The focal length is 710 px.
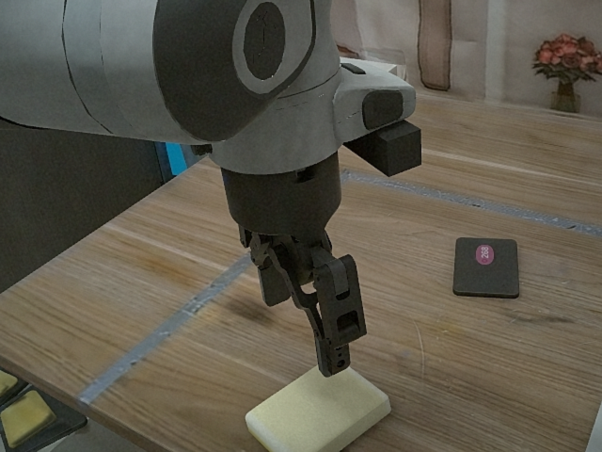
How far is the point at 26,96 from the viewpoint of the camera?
0.317 metres

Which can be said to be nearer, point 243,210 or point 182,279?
point 243,210

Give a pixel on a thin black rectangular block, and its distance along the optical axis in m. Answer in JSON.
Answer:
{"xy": [494, 270], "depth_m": 0.738}

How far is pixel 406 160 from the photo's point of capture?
440mm

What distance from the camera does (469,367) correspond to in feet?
2.090

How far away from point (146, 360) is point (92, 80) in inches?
17.55

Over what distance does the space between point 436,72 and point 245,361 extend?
62.6 cm

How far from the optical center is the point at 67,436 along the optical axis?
4.442ft

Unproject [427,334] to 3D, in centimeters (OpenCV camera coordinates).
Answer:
(12.1, 10.4, 67.8)

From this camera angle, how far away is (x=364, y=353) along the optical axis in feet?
2.185

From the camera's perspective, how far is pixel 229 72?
287 mm

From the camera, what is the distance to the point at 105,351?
0.706 m

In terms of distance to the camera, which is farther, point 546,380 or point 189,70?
point 546,380

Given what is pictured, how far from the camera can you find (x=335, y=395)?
0.602 m

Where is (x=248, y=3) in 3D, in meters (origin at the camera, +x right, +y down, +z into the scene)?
(-0.021, -0.090, 0.286)

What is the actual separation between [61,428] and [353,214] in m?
0.818

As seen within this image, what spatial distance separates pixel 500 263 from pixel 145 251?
1.346 feet

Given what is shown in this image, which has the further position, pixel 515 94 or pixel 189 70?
pixel 515 94
